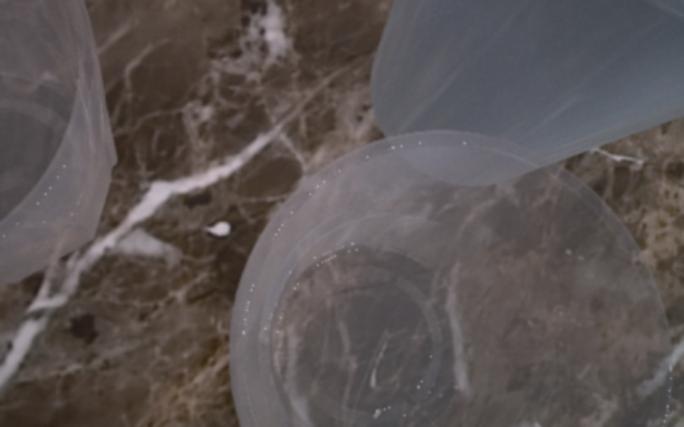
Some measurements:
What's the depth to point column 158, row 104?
22.9 centimeters.
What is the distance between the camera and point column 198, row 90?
23.2 centimeters.
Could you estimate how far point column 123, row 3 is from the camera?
23.3 centimeters.
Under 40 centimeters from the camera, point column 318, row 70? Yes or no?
Yes.
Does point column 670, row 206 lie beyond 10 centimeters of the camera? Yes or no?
Yes.
